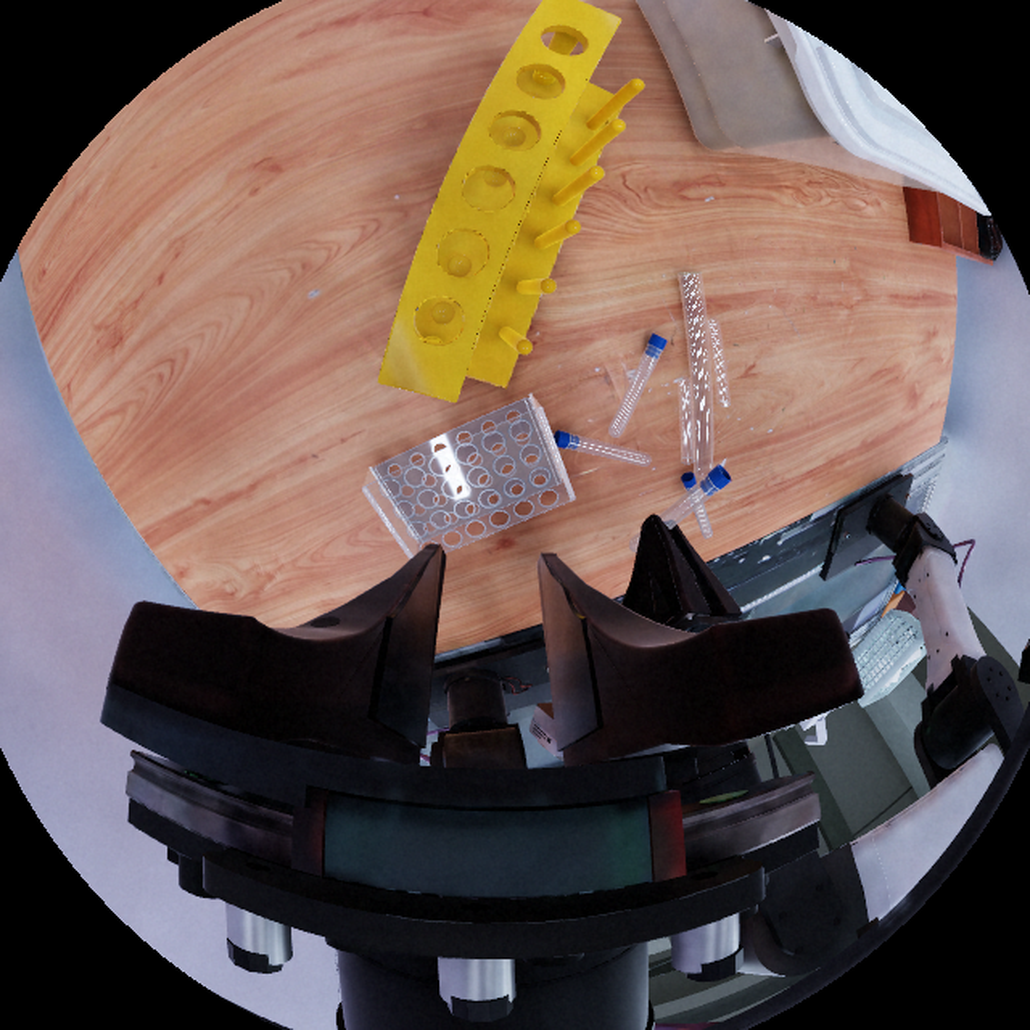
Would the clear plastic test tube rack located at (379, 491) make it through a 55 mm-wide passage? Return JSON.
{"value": false}

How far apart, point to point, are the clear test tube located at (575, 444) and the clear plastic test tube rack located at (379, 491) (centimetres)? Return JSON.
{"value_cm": 14.4}

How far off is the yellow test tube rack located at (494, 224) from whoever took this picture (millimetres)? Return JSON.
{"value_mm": 131}

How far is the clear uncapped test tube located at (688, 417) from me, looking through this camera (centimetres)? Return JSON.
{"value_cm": 28.3}

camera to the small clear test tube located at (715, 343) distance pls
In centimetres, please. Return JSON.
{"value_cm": 25.3}

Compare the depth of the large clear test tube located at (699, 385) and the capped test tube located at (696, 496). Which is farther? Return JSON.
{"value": "large clear test tube"}

